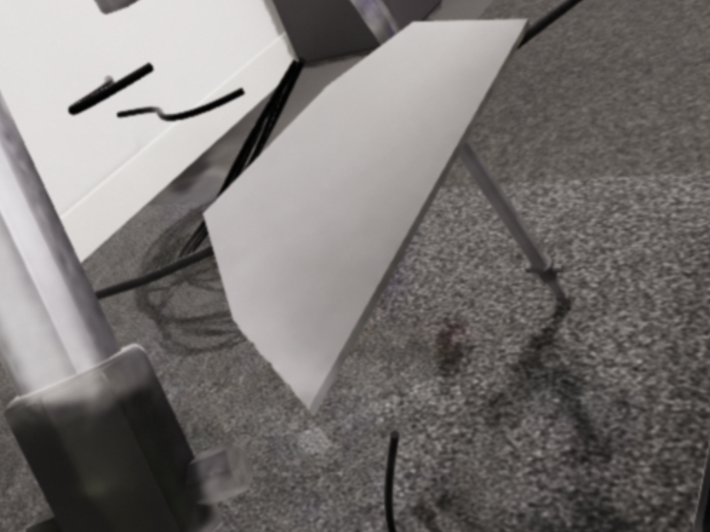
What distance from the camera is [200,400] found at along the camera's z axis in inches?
37.70

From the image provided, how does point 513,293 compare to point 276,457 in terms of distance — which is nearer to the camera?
point 276,457

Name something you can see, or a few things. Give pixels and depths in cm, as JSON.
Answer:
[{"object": "flat panel", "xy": [319, 216], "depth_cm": 14.3}]

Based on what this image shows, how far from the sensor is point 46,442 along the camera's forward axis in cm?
13.7

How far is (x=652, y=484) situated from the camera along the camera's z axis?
0.612m

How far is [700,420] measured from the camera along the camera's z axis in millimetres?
646

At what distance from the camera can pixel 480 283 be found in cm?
93.6

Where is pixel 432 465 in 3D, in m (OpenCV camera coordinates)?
(0.083, 0.214, 0.717)

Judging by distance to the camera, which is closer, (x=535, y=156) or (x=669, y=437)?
(x=669, y=437)

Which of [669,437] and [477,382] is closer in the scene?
[669,437]

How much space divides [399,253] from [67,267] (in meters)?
0.075

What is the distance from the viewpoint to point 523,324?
83.9cm

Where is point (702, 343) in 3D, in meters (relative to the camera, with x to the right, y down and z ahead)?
(0.366, 0.082, 0.718)

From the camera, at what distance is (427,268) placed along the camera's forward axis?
101.0cm

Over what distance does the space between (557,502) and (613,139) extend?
0.680 m

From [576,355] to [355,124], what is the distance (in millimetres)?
656

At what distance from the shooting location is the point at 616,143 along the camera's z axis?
3.591ft

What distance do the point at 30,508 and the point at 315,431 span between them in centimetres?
42.5
